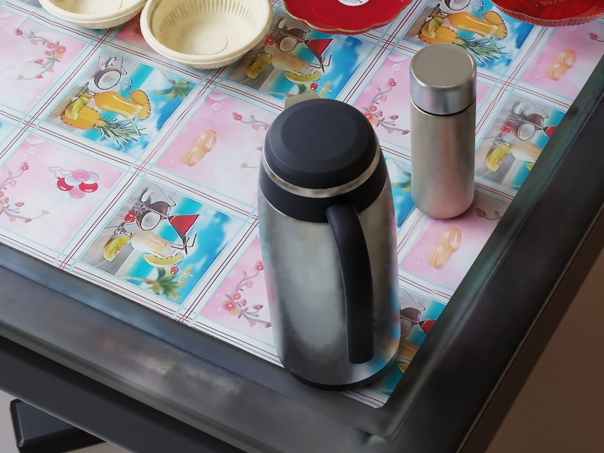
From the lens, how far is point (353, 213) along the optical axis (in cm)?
144.4

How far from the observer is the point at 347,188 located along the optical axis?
4.730 feet

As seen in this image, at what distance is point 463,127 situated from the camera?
5.544ft

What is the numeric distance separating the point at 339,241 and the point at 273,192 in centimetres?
7.6

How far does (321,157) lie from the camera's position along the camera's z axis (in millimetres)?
1436

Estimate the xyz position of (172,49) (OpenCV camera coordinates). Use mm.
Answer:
(-151, -206, 1970)

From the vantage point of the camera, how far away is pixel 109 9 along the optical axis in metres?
2.021

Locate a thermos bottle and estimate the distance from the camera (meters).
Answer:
[444, 162], 1.721 meters

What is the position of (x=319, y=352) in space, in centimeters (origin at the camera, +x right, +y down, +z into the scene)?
(1.7, 11.9, 160.6)

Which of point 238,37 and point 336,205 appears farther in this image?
point 238,37

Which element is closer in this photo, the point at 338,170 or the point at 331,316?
the point at 338,170

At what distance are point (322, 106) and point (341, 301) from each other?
0.613ft

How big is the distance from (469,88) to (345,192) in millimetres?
268

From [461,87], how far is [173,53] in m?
0.401

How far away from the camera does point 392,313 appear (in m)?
1.612

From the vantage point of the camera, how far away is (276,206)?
57.93 inches

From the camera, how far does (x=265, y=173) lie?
1468 millimetres

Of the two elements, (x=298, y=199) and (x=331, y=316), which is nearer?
(x=298, y=199)

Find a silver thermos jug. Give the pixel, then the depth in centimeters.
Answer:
[342, 348], 159.9 centimeters
